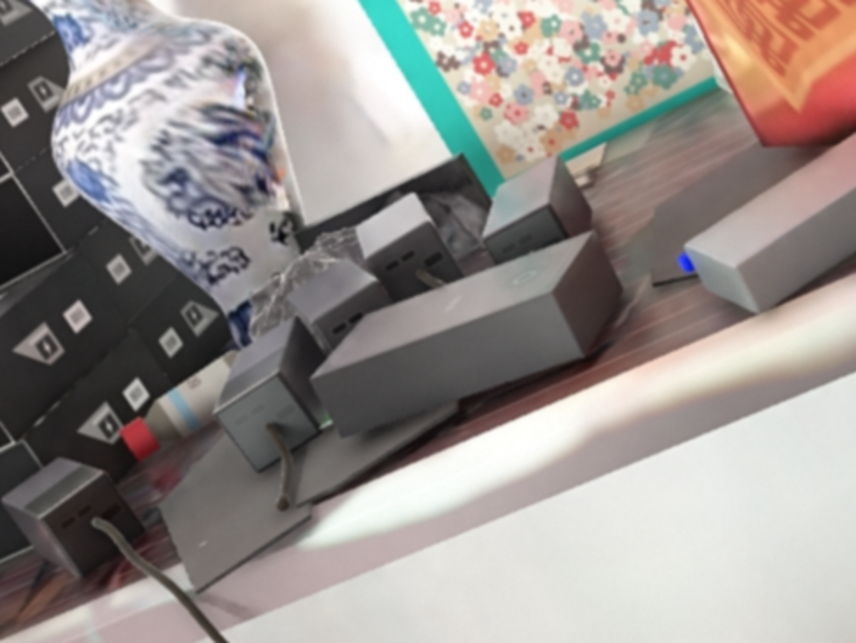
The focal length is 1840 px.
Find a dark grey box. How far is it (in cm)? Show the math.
Pixel: (541, 333)
Edge pixels: (337, 434), (623, 286)
Apparent span = √((623 − 337)² + (434 − 286)²) = 322 px
Physical span ≈ 18.8 cm
Distance from the camera = focal length × physical span / apparent span = 1840 × 18.8 / 322 = 107.4 cm
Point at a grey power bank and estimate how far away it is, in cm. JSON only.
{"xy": [70, 519], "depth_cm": 116.7}
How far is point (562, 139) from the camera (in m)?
1.494
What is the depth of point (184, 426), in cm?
135.3
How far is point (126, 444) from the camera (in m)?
1.346
